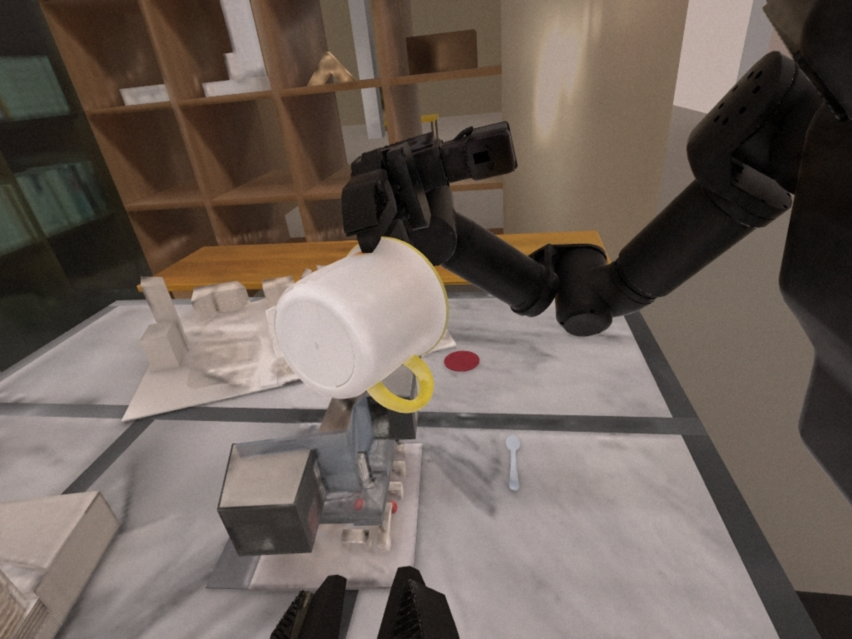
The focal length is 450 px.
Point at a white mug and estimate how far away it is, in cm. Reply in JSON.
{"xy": [390, 285], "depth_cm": 30.1}
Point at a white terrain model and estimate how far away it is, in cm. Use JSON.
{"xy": [201, 369], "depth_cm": 119.5}
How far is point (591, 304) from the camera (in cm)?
61.0
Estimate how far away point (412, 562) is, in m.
0.68
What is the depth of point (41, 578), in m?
0.63
